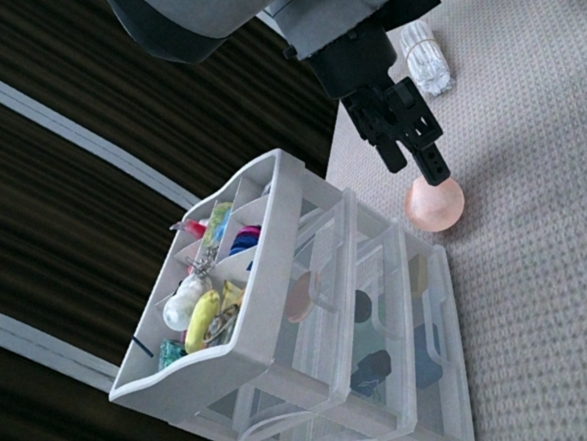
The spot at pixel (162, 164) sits 118.2 cm from the camera.
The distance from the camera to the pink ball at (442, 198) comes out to 46.0 cm.
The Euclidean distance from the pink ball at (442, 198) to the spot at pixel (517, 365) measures 17.1 cm.
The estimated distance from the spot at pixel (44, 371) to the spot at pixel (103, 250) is 27.9 cm.
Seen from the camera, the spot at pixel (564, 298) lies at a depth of 34.7 cm.
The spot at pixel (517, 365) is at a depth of 35.5 cm.
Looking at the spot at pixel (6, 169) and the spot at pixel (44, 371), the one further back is the spot at pixel (6, 169).
